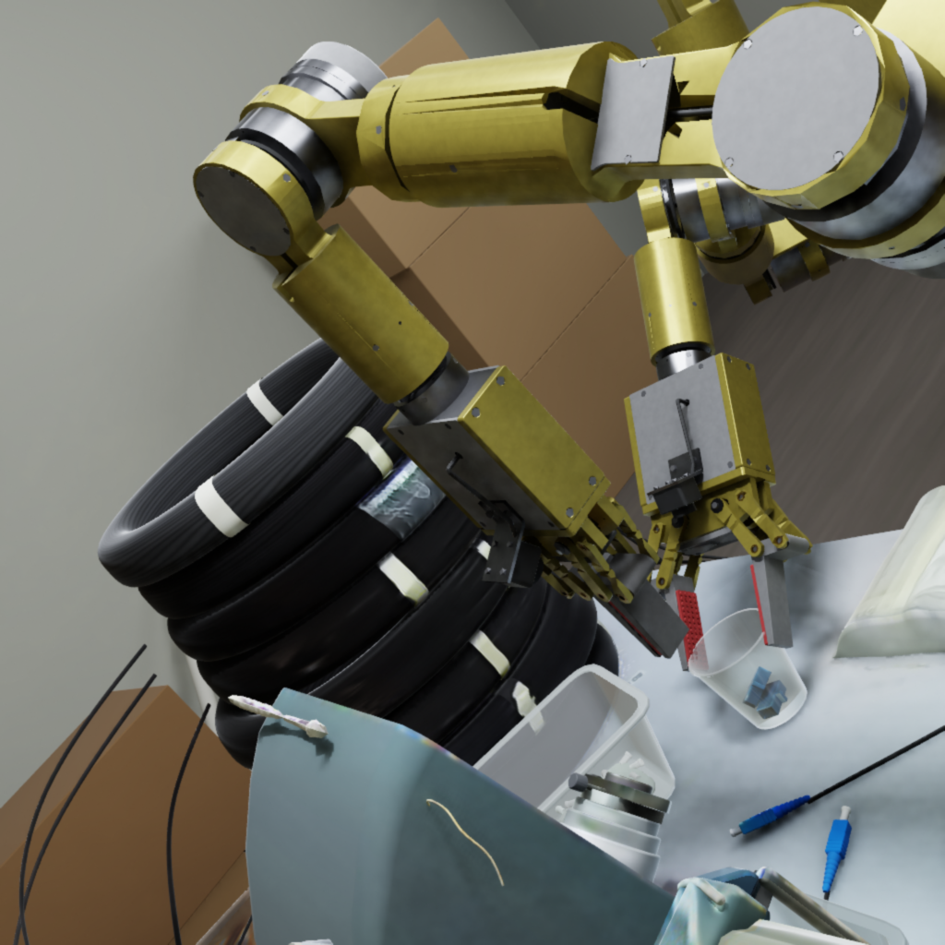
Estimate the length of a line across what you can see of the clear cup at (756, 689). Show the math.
Actual size ≈ 8.3 cm
Opposite edges: (713, 625), (780, 725)
Size in pixels = √((780 - 713)² + (725 - 625)²) = 120 px
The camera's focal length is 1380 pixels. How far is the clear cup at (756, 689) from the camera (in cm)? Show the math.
Distance from the camera = focal length × actual size / size in pixels = 1380 × 8.3 / 120 = 95.5 cm
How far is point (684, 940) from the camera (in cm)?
51.4
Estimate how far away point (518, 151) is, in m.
0.582
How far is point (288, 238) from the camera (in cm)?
69.6
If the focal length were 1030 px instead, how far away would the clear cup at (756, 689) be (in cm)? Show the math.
Distance from the camera = focal length × actual size / size in pixels = 1030 × 8.3 / 120 = 71.2 cm
